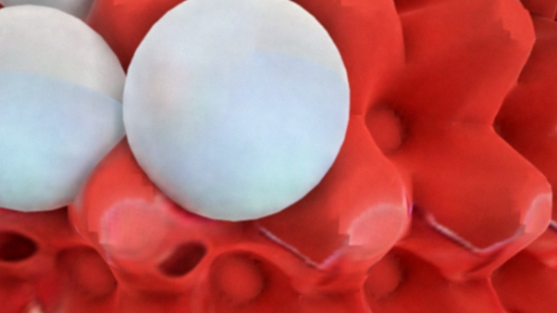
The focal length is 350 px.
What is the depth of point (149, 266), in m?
0.068
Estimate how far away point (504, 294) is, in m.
0.099
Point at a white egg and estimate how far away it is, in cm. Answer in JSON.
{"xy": [276, 128], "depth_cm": 4.7}
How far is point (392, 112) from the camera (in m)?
0.107
